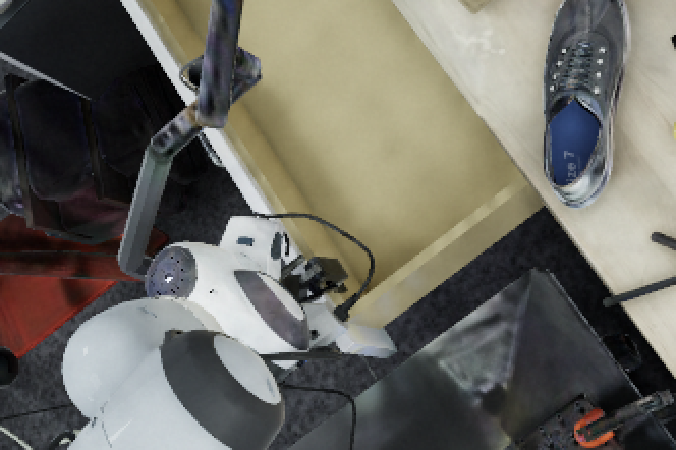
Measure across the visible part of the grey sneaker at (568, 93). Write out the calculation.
Real span ≈ 8.2 cm
Opposite edges: (541, 89), (618, 101)
Apparent span = √((618 - 541)² + (101 - 89)²) = 78 px
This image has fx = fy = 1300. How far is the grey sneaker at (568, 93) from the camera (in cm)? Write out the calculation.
Distance = focal length · real span / apparent span = 1300 · 8.2 / 78 = 136.7 cm
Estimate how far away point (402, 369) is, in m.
1.591
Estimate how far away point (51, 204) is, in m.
2.592
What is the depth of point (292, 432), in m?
2.477
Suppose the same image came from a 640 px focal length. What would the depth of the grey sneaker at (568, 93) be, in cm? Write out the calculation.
Distance = focal length · real span / apparent span = 640 · 8.2 / 78 = 67.3 cm
